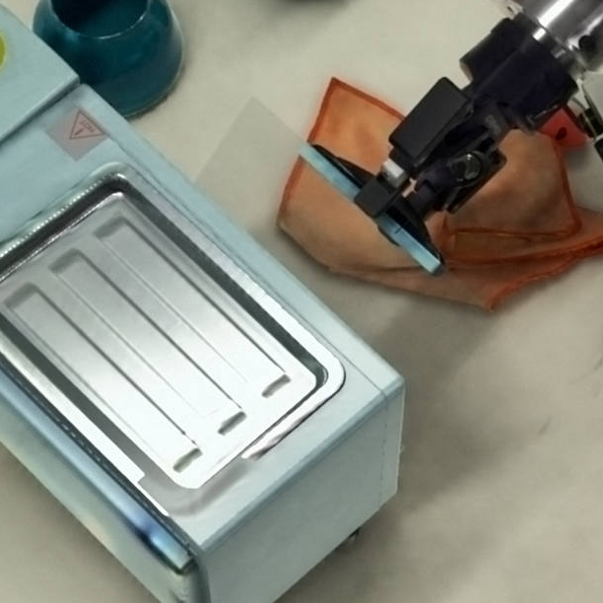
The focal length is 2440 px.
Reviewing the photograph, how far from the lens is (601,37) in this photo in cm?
166.9

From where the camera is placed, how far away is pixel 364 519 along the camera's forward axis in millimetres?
1692

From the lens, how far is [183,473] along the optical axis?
5.039ft

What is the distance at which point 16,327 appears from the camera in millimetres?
1585

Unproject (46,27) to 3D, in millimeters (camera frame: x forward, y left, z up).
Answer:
(1863, 194, 209)

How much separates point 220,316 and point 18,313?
0.131 metres

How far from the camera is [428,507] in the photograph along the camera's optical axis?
1.736m

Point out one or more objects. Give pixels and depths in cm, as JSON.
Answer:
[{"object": "light blue toaster oven", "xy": [267, 195], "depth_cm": 173.9}, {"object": "metal tray", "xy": [170, 339], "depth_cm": 158.1}]

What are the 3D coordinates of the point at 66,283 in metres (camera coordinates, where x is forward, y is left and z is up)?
(1.600, 0.154, 0.012)

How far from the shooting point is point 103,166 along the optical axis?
5.354 feet

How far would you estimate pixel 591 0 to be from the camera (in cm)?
166.2

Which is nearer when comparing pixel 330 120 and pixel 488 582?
pixel 488 582

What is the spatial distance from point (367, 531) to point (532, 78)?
34.0cm

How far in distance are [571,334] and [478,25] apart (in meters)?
0.286

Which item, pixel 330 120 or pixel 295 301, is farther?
pixel 330 120

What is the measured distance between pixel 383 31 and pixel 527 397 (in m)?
0.341

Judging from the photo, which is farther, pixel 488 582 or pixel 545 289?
pixel 545 289

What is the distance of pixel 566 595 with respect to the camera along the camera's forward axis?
1703mm
